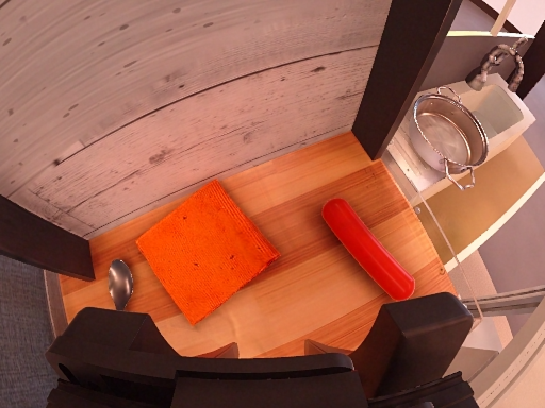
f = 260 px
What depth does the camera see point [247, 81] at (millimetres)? 162 millimetres
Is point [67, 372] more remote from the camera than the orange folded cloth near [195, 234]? No
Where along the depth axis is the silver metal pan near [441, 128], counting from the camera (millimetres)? 257 millimetres
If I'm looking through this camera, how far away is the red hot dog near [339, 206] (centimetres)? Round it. 22 centimetres
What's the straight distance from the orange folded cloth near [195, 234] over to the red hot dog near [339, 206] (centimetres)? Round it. 13 centimetres
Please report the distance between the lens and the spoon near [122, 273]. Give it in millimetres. 225 millimetres
